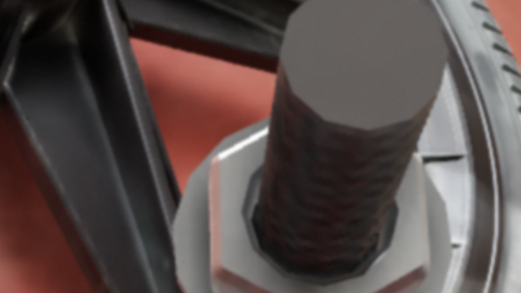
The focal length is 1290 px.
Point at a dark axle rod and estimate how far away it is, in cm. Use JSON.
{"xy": [292, 193], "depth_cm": 7.6}
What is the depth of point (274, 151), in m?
0.075
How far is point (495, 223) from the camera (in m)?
0.464
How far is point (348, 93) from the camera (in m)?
0.065
